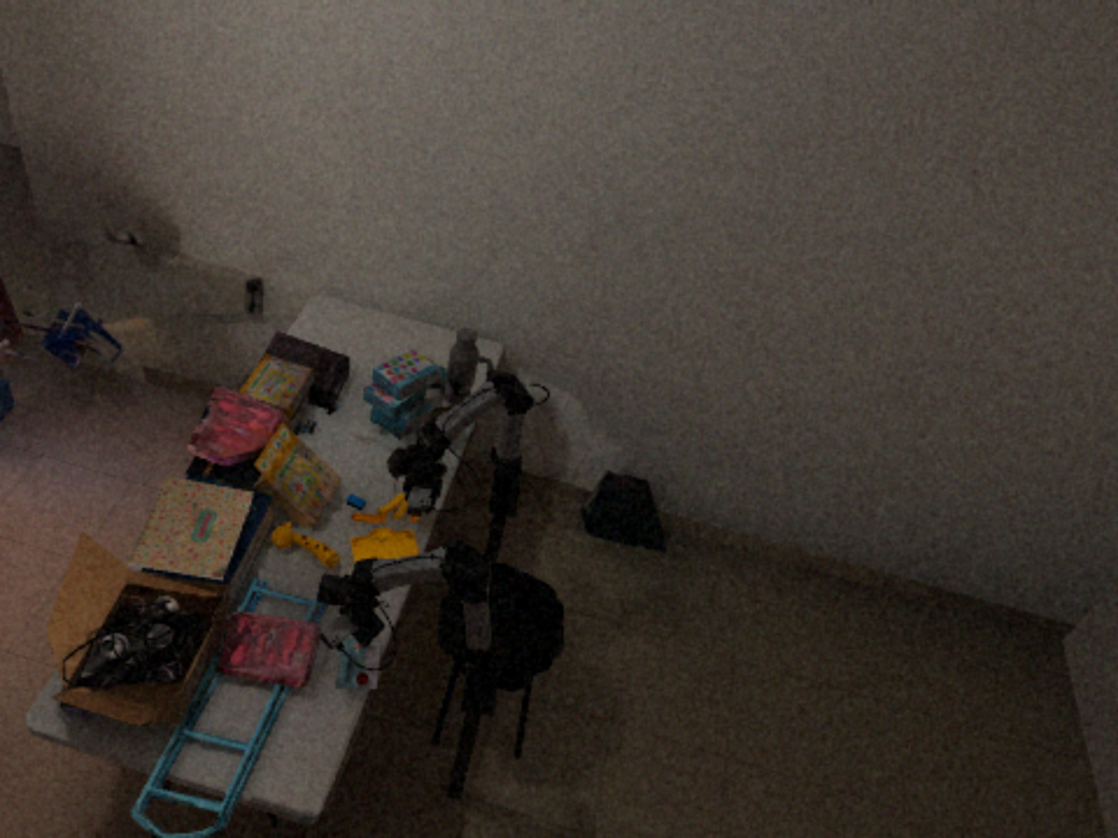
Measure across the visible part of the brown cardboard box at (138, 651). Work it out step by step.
Real size ≈ 35.6 cm
Endpoints: (51, 613), (202, 680)
Size in pixels = √((202 − 51)² + (680 − 613)²) = 165 px
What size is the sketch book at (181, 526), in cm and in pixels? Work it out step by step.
Real size ≈ 23.3 cm
Endpoints: (147, 520), (238, 537)
Size in pixels = √((238 − 147)² + (537 − 520)²) = 93 px
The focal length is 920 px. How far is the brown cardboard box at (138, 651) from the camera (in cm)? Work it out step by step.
Distance = focal length × real size / size in pixels = 920 × 35.6 / 165 = 198.5 cm
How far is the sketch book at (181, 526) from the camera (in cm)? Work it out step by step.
Distance = focal length × real size / size in pixels = 920 × 23.3 / 93 = 230.5 cm
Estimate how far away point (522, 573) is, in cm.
274.9
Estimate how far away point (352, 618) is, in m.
2.12
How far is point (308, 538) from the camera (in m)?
2.45
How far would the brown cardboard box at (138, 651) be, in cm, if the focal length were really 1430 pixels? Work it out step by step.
Distance = focal length × real size / size in pixels = 1430 × 35.6 / 165 = 308.5 cm
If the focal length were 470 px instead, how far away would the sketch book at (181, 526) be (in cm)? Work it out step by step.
Distance = focal length × real size / size in pixels = 470 × 23.3 / 93 = 117.8 cm
